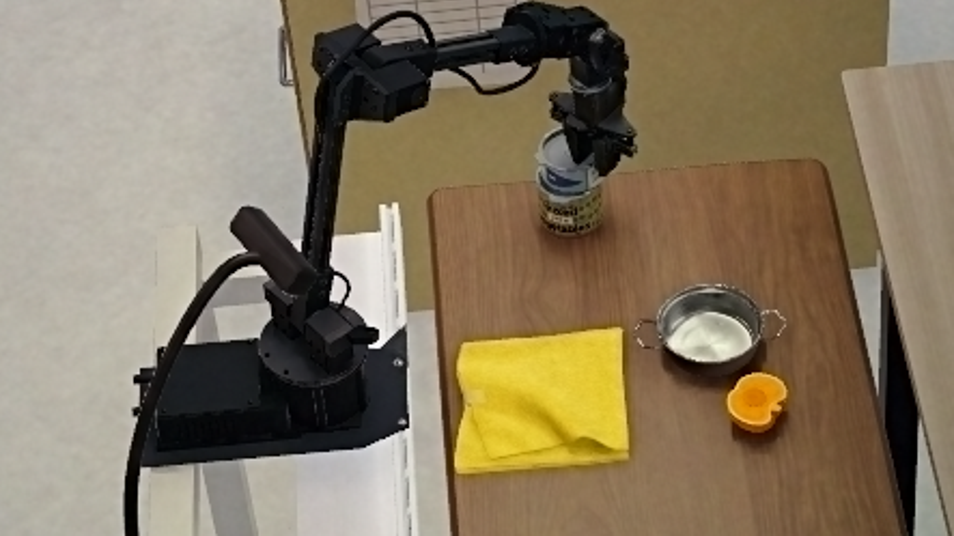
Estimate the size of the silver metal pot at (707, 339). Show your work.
Actual size ≈ 9.8 cm
Edge pixels: (665, 302), (753, 354)
Size in pixels = √((753 - 665)² + (354 - 302)²) = 102 px
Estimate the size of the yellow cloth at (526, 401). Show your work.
Actual size ≈ 14.5 cm
Edge pixels: (465, 406), (624, 394)
Size in pixels = √((624 - 465)² + (406 - 394)²) = 159 px
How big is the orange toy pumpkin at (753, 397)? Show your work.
Actual size ≈ 4.7 cm
Edge pixels: (738, 382), (774, 418)
Size in pixels = √((774 - 738)² + (418 - 382)²) = 51 px
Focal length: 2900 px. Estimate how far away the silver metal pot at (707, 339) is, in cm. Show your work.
Distance from the camera = focal length × actual size / size in pixels = 2900 × 9.8 / 102 = 278.6 cm
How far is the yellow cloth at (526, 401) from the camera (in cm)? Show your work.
Distance from the camera = focal length × actual size / size in pixels = 2900 × 14.5 / 159 = 264.5 cm
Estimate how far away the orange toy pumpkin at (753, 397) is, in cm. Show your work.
Distance from the camera = focal length × actual size / size in pixels = 2900 × 4.7 / 51 = 267.3 cm
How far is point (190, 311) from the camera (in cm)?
230.5
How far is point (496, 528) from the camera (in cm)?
255.5
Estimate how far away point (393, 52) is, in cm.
248.9
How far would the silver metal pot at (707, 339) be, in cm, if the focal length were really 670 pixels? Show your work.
Distance from the camera = focal length × actual size / size in pixels = 670 × 9.8 / 102 = 64.4 cm
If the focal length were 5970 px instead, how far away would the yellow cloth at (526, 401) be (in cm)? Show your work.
Distance from the camera = focal length × actual size / size in pixels = 5970 × 14.5 / 159 = 544.4 cm
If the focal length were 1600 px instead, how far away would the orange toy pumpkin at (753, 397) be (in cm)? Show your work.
Distance from the camera = focal length × actual size / size in pixels = 1600 × 4.7 / 51 = 147.5 cm
